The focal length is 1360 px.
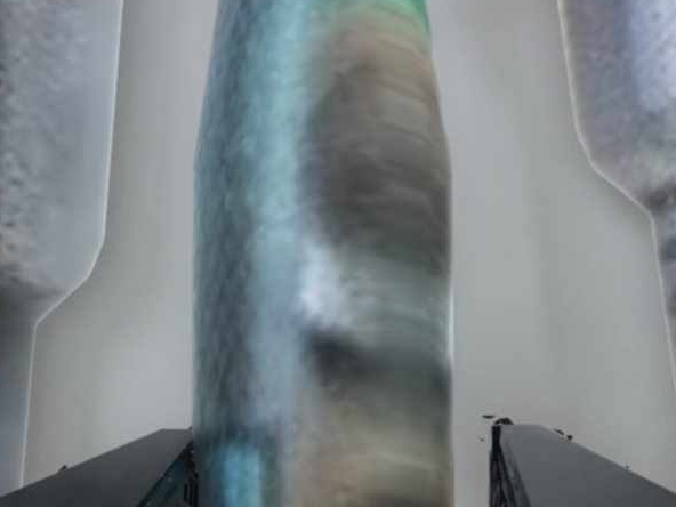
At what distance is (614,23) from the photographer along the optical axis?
0.099m

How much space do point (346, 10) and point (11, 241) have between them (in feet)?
0.131

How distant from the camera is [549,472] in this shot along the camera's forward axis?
0.066 metres

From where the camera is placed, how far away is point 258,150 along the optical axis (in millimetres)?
73

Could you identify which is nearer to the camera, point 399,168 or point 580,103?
point 399,168

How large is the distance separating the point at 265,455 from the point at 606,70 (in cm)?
4.5

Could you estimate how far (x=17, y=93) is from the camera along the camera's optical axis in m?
0.102

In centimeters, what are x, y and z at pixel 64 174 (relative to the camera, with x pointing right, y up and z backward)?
(-2.1, 0.6, -10.5)

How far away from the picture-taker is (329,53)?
73 millimetres

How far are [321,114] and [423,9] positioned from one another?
1.0 cm

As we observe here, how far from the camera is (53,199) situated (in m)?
0.104

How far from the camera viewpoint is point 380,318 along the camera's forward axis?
72mm

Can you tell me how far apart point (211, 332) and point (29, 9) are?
40 millimetres

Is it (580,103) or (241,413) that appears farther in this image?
(580,103)

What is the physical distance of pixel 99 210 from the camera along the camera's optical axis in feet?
0.360

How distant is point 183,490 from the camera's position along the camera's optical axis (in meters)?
0.071

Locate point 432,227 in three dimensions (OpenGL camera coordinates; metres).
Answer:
(0.005, 0.001, -0.075)

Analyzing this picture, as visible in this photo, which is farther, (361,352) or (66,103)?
(66,103)

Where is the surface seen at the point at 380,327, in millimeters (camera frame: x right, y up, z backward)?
(2, -4, -72)
